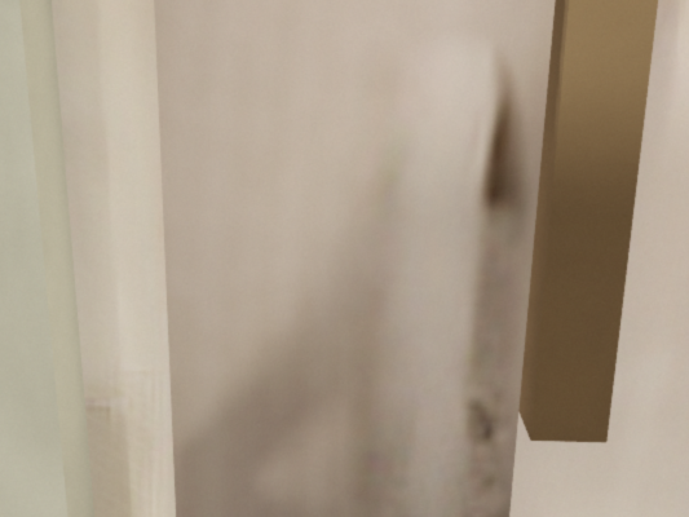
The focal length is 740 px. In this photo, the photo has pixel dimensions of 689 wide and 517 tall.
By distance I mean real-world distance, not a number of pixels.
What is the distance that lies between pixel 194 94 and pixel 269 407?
0.147 ft

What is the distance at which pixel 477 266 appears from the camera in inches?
3.93

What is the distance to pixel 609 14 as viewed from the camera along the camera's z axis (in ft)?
0.298

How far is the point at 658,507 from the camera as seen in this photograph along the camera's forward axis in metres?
0.119

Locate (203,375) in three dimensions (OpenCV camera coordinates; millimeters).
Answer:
(-20, 17, 106)

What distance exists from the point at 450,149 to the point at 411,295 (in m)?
0.021

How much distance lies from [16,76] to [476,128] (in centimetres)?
6.0

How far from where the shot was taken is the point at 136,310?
11.4 centimetres

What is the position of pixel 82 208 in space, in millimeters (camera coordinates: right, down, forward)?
(-39, -7, 111)

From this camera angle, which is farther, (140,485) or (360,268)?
(140,485)

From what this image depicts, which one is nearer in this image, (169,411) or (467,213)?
(467,213)

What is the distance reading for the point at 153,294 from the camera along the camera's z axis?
114 mm

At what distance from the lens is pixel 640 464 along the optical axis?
117mm

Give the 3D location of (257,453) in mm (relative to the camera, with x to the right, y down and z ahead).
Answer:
(-13, 28, 108)

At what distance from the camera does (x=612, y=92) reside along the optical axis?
93 mm

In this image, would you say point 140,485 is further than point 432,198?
Yes

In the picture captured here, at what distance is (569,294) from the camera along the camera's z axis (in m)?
0.100

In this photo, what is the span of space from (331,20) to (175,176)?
1.14 inches

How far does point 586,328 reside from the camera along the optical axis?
0.332 feet

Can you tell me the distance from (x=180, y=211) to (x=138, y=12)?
0.029 metres

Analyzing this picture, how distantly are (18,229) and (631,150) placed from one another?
82mm
